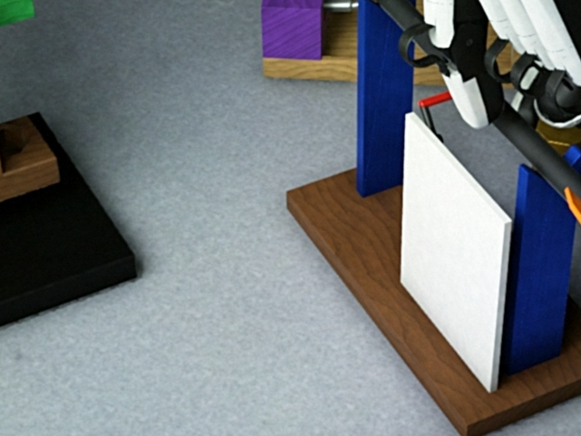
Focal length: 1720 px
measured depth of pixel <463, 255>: 752 mm
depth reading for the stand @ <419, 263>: 801 mm
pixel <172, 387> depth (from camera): 799 mm
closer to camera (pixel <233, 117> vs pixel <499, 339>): pixel <499, 339>
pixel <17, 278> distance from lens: 831 mm
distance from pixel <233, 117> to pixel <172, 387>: 202 mm
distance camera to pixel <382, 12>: 804 mm
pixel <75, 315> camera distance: 836 mm
